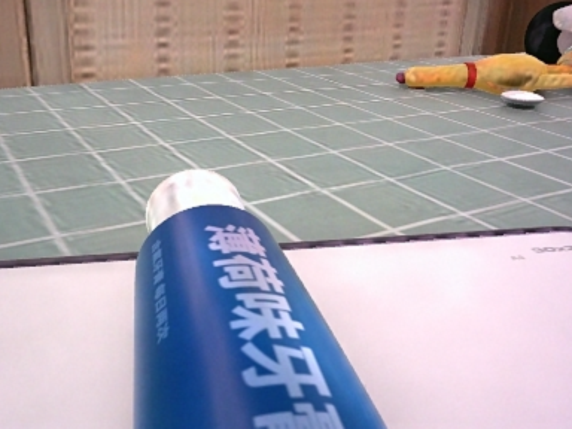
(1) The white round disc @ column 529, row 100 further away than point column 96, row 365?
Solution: yes
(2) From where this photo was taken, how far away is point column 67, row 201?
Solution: approx. 24.7 centimeters
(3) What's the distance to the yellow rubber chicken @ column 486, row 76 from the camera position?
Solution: approx. 48.5 centimeters
